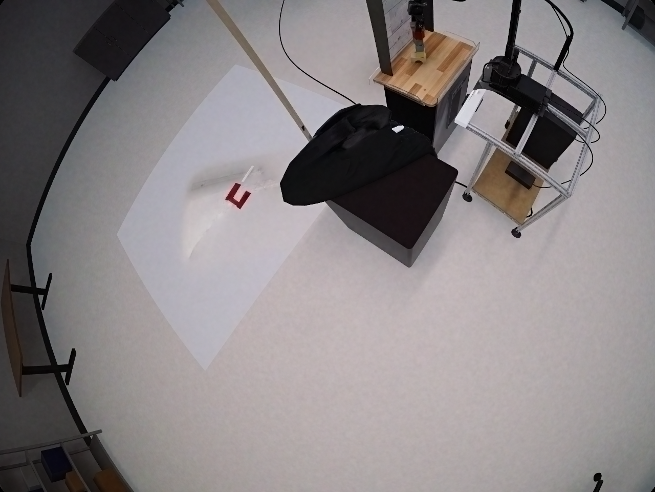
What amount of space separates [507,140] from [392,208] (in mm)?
784

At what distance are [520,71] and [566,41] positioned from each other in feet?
0.91

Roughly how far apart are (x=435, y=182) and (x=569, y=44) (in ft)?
2.46

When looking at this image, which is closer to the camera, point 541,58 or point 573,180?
point 573,180

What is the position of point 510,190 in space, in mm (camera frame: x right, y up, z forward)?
(804, 244, 1033)

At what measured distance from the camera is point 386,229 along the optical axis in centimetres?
81.4

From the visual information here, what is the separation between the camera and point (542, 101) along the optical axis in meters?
0.61

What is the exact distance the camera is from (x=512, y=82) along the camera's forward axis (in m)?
0.64

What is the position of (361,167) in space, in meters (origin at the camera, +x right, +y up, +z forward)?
(0.104, 0.242, 0.841)

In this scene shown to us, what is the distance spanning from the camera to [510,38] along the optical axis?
515mm

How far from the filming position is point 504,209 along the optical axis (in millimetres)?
1030

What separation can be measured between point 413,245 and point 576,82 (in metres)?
0.96

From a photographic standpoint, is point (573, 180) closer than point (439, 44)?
Yes

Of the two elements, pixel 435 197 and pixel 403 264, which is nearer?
pixel 435 197

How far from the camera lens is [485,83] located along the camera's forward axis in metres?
0.72

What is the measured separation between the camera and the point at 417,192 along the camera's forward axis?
31.71 inches

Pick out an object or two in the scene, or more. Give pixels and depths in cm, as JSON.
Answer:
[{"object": "large black box", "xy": [391, 223], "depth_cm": 81.3}, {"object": "black jacket", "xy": [363, 145], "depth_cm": 83.6}]

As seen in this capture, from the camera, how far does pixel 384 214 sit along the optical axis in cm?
82.4
